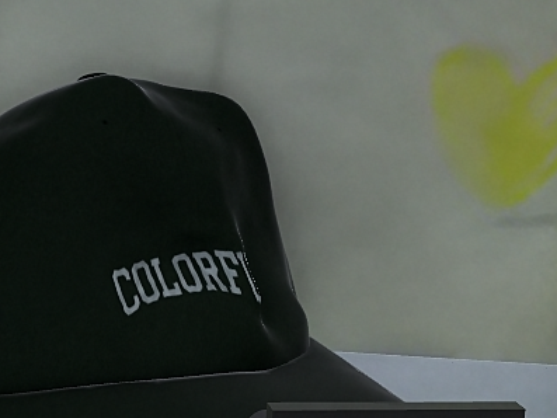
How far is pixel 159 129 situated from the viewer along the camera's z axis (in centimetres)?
46.9

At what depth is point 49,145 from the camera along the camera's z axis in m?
0.45

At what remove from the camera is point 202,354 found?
1.513 ft

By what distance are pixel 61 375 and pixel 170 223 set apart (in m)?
0.07

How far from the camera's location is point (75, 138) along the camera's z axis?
1.488 feet

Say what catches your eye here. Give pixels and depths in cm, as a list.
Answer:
- black cap (89, 216): 44.8 cm

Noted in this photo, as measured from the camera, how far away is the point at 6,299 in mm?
438

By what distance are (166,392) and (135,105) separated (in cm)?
11.1

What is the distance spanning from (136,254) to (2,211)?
53mm

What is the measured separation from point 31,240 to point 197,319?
71 millimetres

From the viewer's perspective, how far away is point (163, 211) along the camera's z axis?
0.47m

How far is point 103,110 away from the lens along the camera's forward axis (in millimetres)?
462

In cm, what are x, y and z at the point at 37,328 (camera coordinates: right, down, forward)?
(-8.8, 4.4, 43.7)

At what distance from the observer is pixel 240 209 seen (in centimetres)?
50.2

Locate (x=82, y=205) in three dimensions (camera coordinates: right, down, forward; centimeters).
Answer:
(-7.3, -0.1, 44.8)
